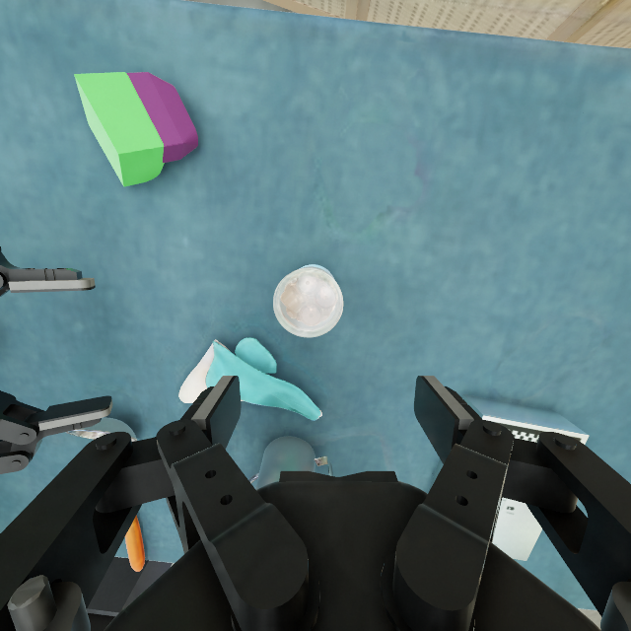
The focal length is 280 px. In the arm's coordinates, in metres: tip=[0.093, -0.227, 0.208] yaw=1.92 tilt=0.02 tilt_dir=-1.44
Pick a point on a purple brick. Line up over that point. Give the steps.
Purple brick: pixel (169, 109)
Going straight down, the gripper lands at: (324, 308)
Offset right in the image ≈ -0.143 m
Offset up in the image ≈ 0.190 m
Image right, in the arm's axes = (cos(yaw), sin(yaw)) = (cos(1.92), sin(1.92)) = (-0.342, 0.940)
Image up, in the arm's axes = (-sin(yaw), cos(yaw)) = (-0.940, -0.342)
Move = offset right · image right + offset up · image up = -0.143 · (-0.342, 0.940) + 0.190 · (-0.940, -0.342) = (-0.130, -0.199) m
Target = tip + move = (0.093, -0.227) + (-0.130, -0.199) = (-0.037, -0.426) m
Distance to move = √((-0.130)² + (-0.199)²) = 0.238 m
Lined up before moving (within 0.02 m)? 0.238 ≥ 0.02, so no
